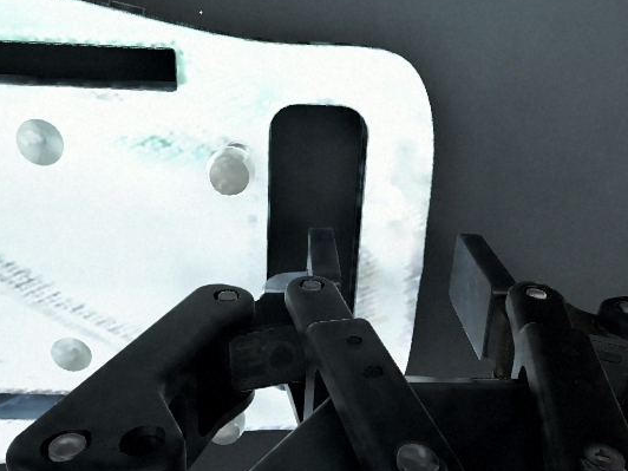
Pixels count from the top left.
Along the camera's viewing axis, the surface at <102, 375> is 0.091 metres out.
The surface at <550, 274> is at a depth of 0.199 metres.
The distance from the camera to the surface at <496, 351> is 0.133 metres.
